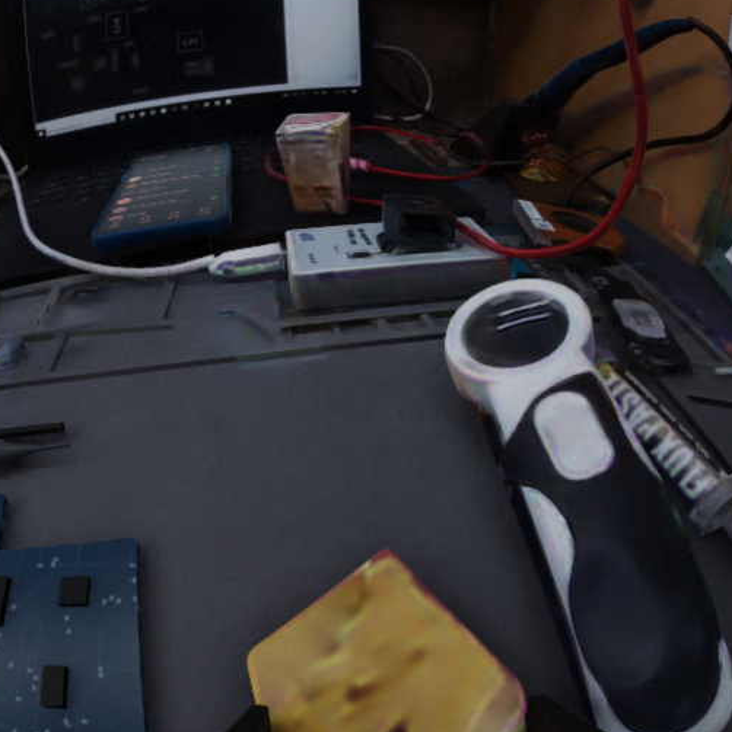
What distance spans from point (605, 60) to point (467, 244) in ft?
0.543

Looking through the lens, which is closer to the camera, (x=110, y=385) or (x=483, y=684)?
(x=483, y=684)

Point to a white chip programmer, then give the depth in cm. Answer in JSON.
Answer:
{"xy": [366, 255], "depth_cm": 21.9}

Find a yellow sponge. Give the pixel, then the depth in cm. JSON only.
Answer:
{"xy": [414, 684], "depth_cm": 8.7}

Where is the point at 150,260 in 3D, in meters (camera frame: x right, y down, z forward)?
(-0.110, -0.054, 0.248)

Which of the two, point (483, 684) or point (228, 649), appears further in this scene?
point (228, 649)

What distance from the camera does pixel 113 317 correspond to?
8.65 inches

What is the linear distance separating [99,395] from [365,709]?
0.146 metres

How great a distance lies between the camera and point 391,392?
182 mm

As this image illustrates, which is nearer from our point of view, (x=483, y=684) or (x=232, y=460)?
(x=483, y=684)

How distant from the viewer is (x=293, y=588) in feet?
0.401

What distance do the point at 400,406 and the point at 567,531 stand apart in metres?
0.080

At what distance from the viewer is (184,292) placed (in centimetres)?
23.6

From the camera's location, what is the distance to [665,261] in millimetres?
280

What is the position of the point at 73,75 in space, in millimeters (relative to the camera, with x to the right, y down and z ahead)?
(-259, -259, 364)

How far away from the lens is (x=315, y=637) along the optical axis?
0.095 m

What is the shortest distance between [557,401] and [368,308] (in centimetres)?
10.9

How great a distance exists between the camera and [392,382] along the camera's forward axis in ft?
0.610

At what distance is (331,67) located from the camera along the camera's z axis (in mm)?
427
